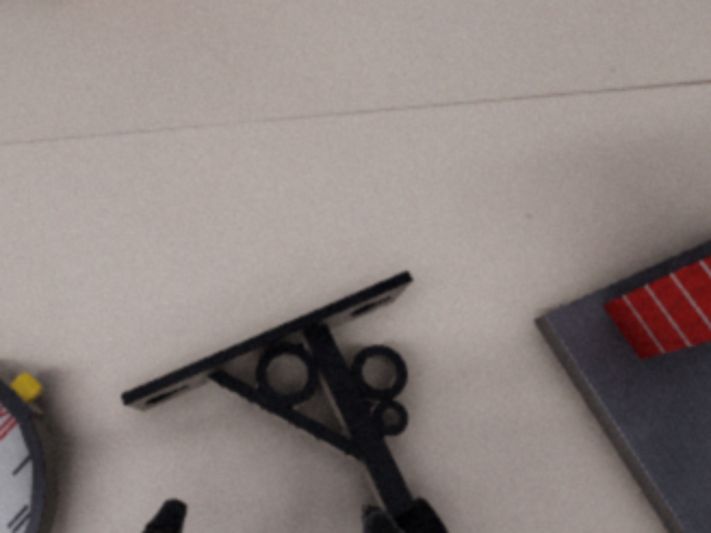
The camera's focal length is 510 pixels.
- Which is at a greater distance from the camera, the surface at (22,85) or the bracket seen at (321,341)?
- The surface at (22,85)
- Which is at a greater distance from the camera, the surface at (634,518) or the surface at (705,174)?
- The surface at (705,174)
- Which is at a greater distance from the camera, the surface at (42,514) or the surface at (584,148)?
- The surface at (584,148)
- depth of the surface at (701,386)
- 22.4 cm
